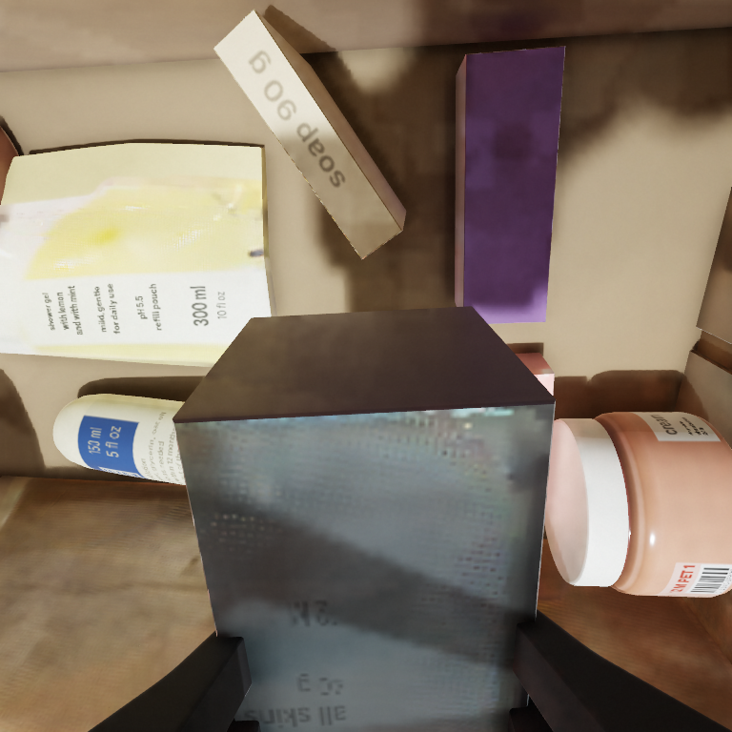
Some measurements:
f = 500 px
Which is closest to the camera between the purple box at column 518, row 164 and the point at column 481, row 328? The point at column 481, row 328.
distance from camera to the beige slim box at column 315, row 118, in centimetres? 16.5 cm.
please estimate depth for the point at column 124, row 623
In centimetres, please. 23.9 cm.
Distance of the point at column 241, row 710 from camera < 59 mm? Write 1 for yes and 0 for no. 0
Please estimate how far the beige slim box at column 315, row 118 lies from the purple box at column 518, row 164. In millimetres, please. 90 mm.
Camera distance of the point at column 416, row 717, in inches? 3.4 in.
